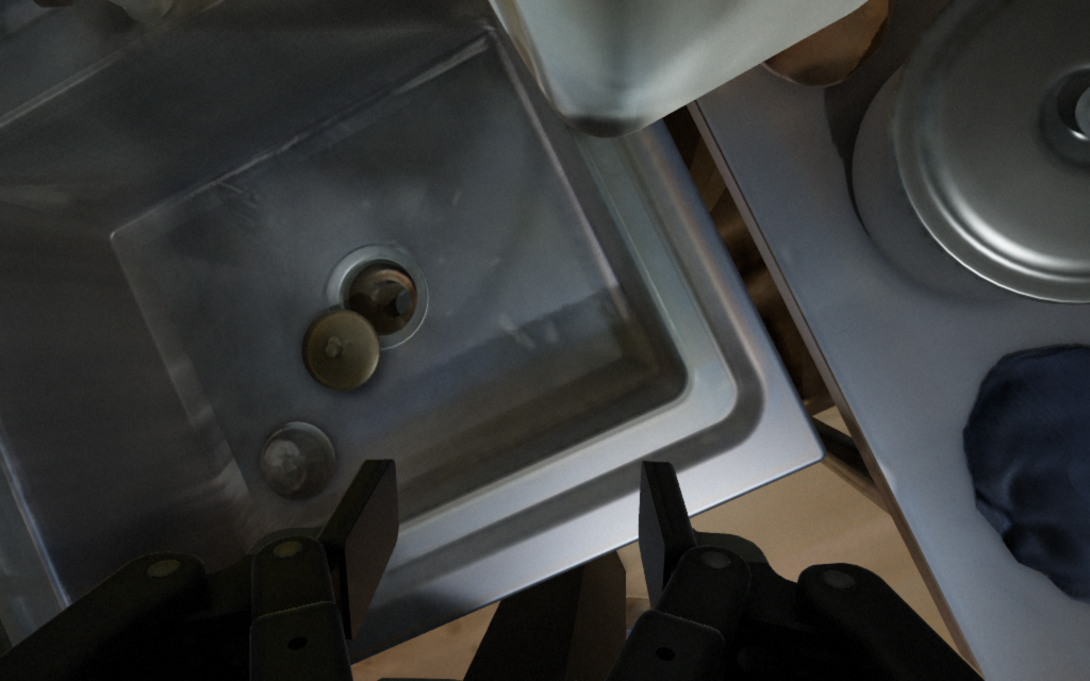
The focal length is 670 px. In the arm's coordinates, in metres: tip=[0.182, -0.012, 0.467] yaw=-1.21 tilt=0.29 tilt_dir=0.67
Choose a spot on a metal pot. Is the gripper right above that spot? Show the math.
Metal pot: at (882, 220)
Spot straight below the gripper: (596, 379)
Gap right in the picture ~ 0.174 m
Gap up in the picture ~ 0.111 m
Picture right, in the arm's axes = (cos(yaw), sin(yaw)) = (cos(-1.21), sin(-1.21)) = (0.353, -0.936)
Picture up, in the arm's axes = (-sin(yaw), cos(yaw)) = (0.936, 0.353)
Move = gap right * picture right + gap up * picture up = 0.174 * (0.353, -0.936) + 0.111 * (0.936, 0.353) = (0.165, -0.124) m
Target = tip + move = (0.182, -0.012) + (0.165, -0.124) = (0.347, -0.136) m
Length of the move = sqrt(0.165**2 + (-0.124)**2) = 0.206 m
Lined up (within 0.02 m)? 0.206 >= 0.02, so no
